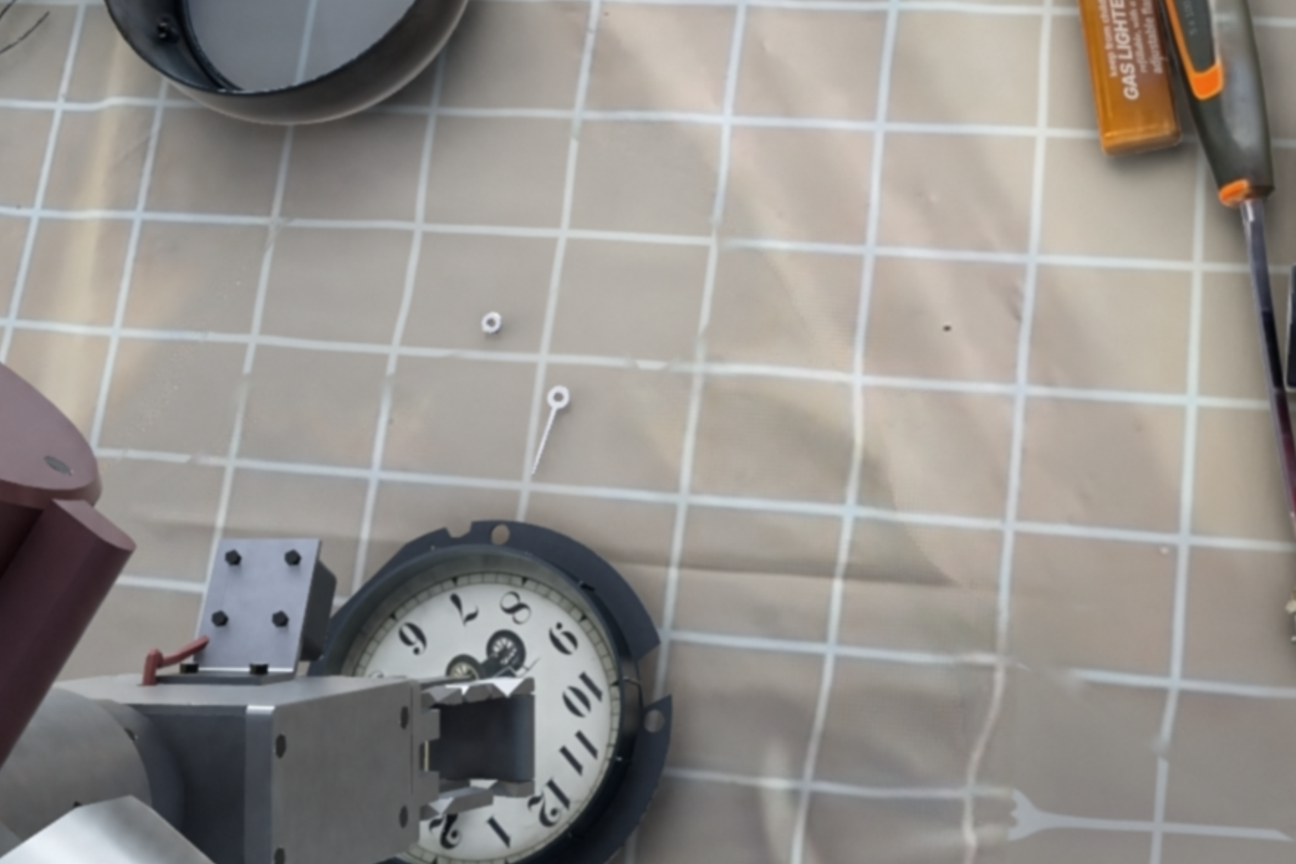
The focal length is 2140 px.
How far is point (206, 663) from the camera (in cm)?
51.5
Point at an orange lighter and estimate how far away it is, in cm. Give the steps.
Position in the image: (1139, 122)
Edges: (1082, 26), (1158, 11)
Apparent span = sqrt((1158 - 1082)^2 + (26 - 11)^2) = 77 px
True span: about 2.4 cm
Distance from the camera = focal length * true span / apparent span = 2140 * 2.4 / 77 = 66.7 cm
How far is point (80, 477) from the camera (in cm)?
29.7
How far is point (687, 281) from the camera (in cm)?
71.2
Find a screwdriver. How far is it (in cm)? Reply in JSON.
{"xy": [1236, 80], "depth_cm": 65.7}
